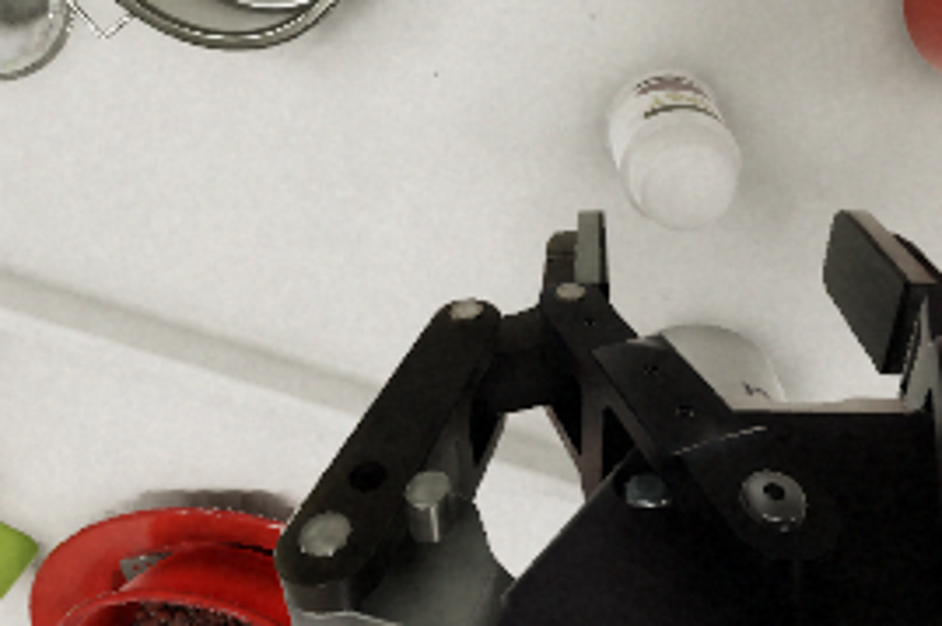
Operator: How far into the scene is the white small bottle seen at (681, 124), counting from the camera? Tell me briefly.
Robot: Around 8.4 inches.
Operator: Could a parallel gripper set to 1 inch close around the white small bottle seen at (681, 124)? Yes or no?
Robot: no
